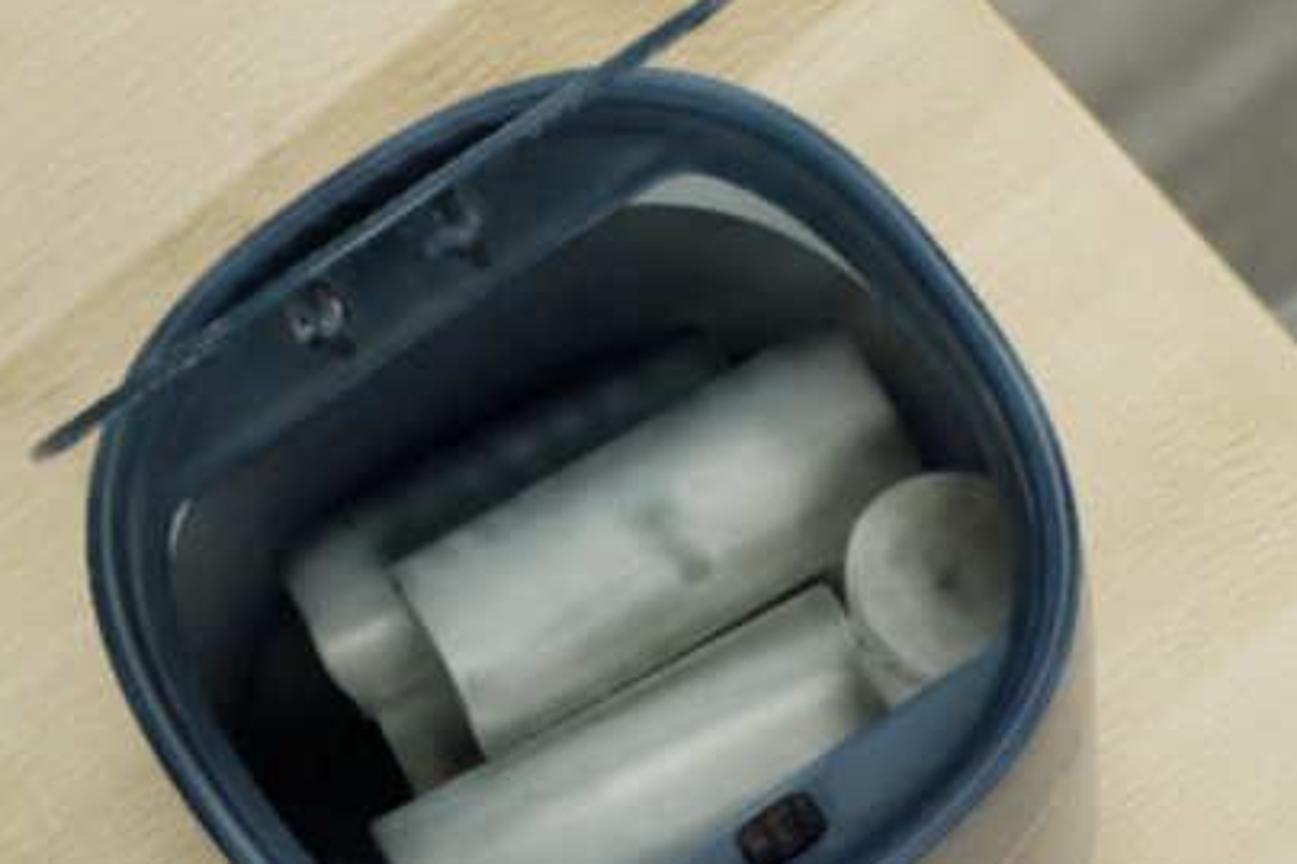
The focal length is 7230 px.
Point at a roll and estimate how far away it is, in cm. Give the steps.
Location: (804, 467)
Edges: (435, 667), (892, 404)
Size in the image = √((892 − 435)² + (667 − 404)²) = 527 px
Real size ≈ 8.1 cm
Distance from the camera = focal length × real size ÷ size in the image = 7230 × 8.1 ÷ 527 = 111.1 cm
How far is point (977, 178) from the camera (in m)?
1.192
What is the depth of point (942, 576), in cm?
108.8
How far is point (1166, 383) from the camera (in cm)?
118.1
